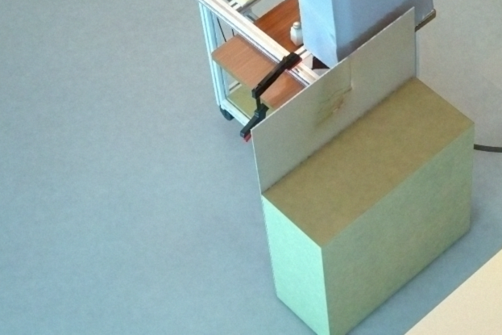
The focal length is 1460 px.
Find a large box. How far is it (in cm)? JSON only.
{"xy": [372, 186], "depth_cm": 424.9}
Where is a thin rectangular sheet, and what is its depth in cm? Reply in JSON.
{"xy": [366, 85], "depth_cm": 431.6}
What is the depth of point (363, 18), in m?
4.144
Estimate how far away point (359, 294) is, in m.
4.517
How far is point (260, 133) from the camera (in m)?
4.057
